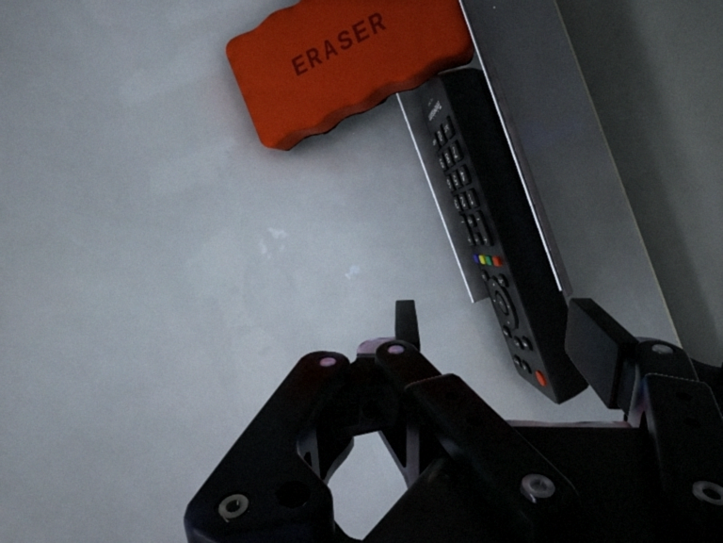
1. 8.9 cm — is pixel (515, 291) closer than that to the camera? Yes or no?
No
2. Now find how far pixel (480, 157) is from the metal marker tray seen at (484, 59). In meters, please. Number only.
0.039
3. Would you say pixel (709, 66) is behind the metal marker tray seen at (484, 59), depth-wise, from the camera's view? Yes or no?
Yes
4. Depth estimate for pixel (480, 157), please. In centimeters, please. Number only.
19.4
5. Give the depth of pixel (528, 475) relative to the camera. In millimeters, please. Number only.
71
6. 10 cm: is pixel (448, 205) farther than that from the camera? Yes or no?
Yes
